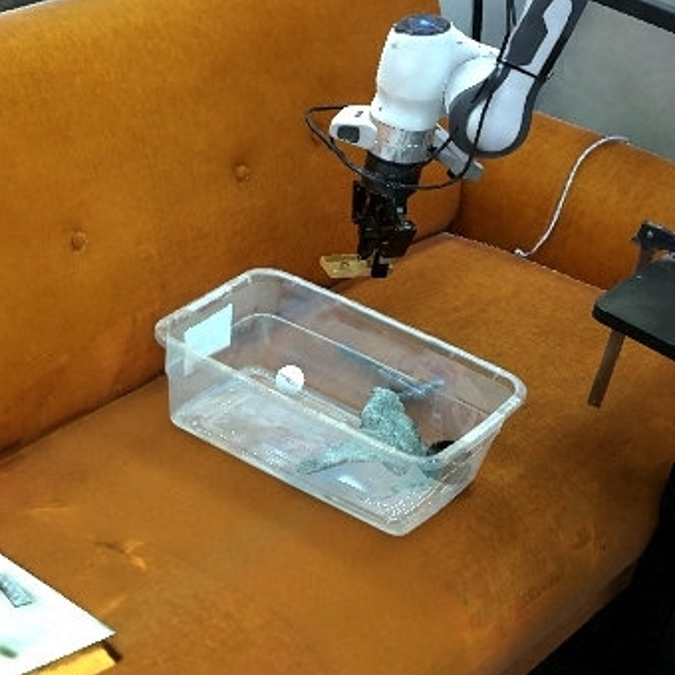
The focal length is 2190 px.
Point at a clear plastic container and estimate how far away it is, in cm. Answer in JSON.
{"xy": [243, 350], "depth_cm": 282.7}
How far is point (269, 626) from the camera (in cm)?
238.5
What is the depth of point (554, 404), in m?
2.906
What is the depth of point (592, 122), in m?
3.452
